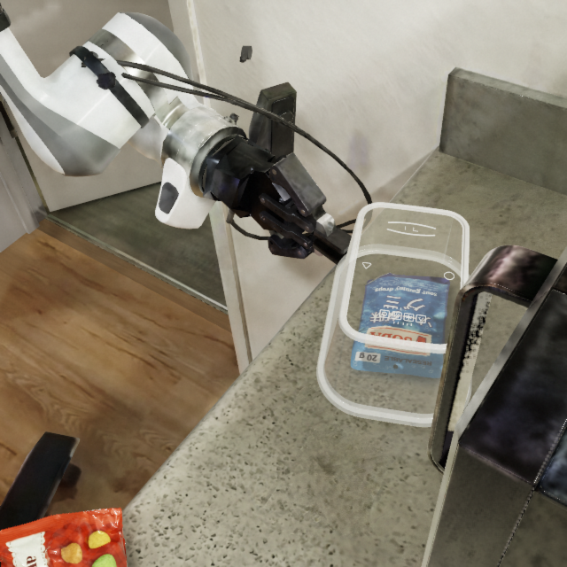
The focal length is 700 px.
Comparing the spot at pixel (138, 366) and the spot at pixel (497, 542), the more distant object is the spot at pixel (138, 366).
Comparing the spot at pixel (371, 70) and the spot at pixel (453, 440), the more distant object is the spot at pixel (371, 70).
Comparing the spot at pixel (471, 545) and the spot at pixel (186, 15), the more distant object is the spot at pixel (186, 15).
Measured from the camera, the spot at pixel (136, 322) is one hundred eighty centimetres away.
